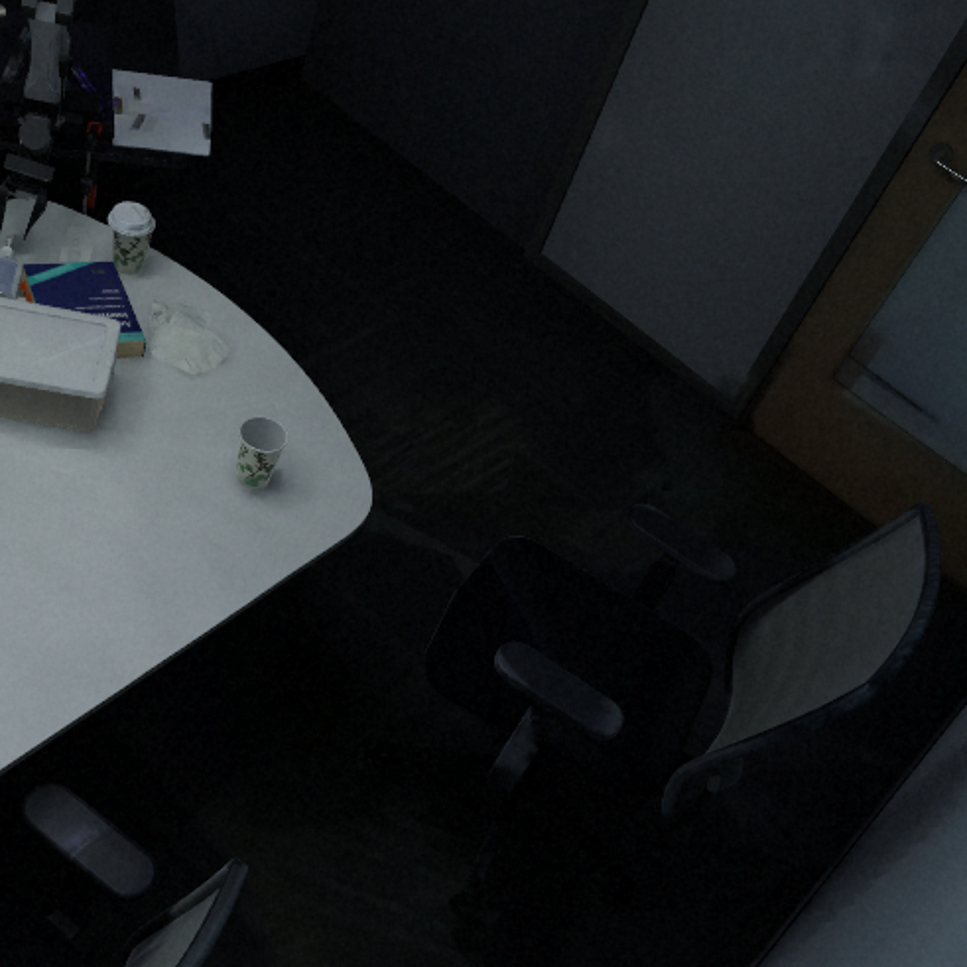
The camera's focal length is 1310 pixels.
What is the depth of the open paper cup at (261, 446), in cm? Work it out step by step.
Actual span ≈ 12.6 cm
Edge pixels: (259, 488), (263, 417)
Apparent span = √((263 − 259)² + (488 − 417)²) = 71 px
Distance = focal length × actual span ÷ apparent span = 1310 × 12.6 ÷ 71 = 232.5 cm
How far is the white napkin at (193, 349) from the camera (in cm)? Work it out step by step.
Actual span ≈ 12.7 cm
Edge pixels: (161, 333), (218, 362)
Apparent span = √((218 − 161)² + (362 − 333)²) = 64 px
Distance = focal length × actual span ÷ apparent span = 1310 × 12.7 ÷ 64 = 260.0 cm
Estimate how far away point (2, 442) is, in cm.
228.8
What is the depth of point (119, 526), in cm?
222.0
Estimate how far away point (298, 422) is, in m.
2.494
